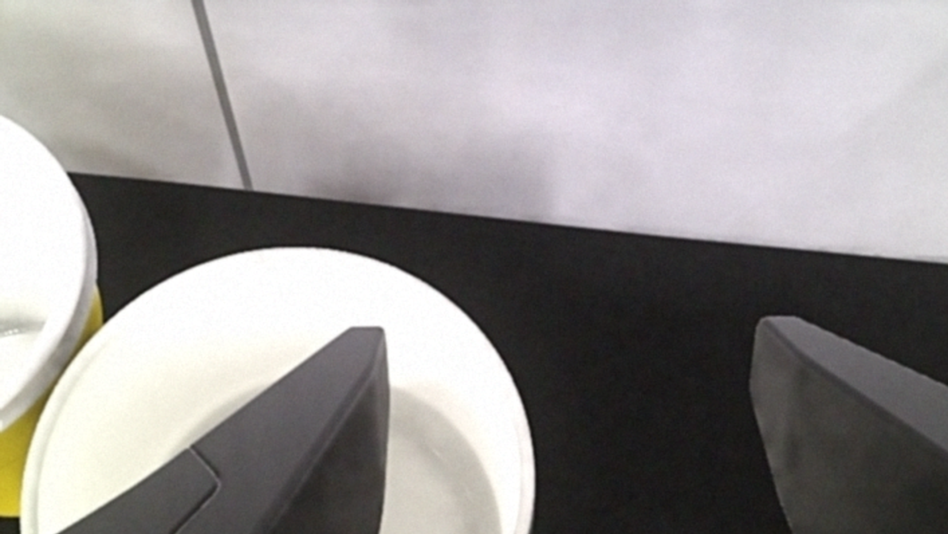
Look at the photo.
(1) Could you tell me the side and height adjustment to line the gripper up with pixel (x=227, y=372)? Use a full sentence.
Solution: For the TCP to aim directly at pixel (x=227, y=372), the required in-plane correction is 68 mm to the left and 56 mm down.
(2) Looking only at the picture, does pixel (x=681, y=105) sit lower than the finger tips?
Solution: No.
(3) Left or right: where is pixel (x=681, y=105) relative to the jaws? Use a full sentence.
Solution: To bring the tool in line with pixel (x=681, y=105), nudge it right.
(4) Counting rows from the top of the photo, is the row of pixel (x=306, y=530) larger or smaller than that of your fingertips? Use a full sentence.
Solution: The row number is larger for pixel (x=306, y=530).
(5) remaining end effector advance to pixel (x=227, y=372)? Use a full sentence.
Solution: Moving straight along its axis, the tool tip reaches the level of pixel (x=227, y=372) after 96 mm.
